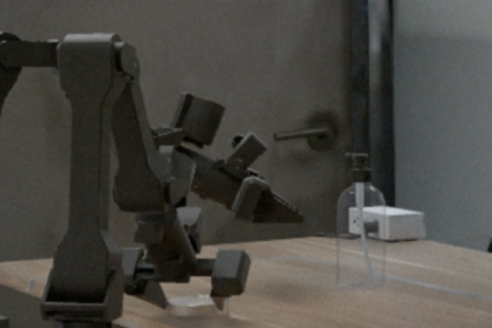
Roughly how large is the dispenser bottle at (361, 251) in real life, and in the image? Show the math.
True span ≈ 15.4 cm
Edge pixels: (361, 182), (361, 290)
Span in the image = 290 - 182 = 108 px
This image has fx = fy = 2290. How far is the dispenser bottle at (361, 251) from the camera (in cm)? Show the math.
Depth = focal length · true span / span in the image = 2290 · 15.4 / 108 = 326.5 cm
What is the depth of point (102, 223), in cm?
269.6
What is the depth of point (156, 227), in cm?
290.4
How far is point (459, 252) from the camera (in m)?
3.647
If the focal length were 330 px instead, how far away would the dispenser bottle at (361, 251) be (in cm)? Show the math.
Depth = focal length · true span / span in the image = 330 · 15.4 / 108 = 47.1 cm
